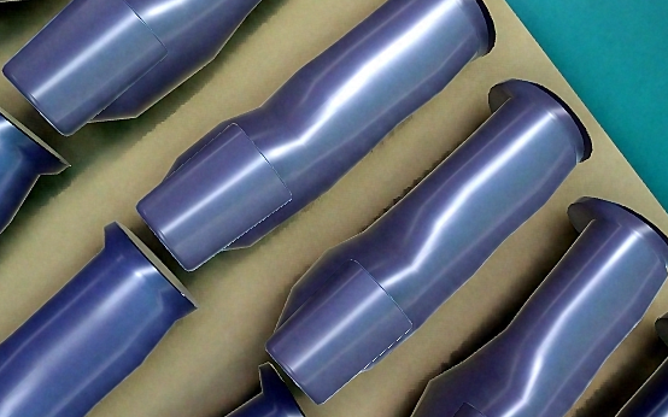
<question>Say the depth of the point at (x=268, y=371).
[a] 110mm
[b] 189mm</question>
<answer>[b]</answer>
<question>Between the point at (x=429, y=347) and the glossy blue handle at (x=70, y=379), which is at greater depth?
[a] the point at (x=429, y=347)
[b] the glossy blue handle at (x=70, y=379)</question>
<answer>[a]</answer>
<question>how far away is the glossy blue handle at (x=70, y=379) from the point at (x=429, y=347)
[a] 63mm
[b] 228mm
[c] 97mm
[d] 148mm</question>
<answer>[c]</answer>
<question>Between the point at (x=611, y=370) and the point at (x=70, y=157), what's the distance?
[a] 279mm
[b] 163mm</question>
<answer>[b]</answer>
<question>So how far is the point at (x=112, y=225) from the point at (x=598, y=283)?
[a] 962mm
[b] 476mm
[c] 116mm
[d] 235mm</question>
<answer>[c]</answer>
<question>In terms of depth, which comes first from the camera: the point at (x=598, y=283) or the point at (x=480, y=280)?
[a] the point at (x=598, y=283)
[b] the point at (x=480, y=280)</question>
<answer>[a]</answer>
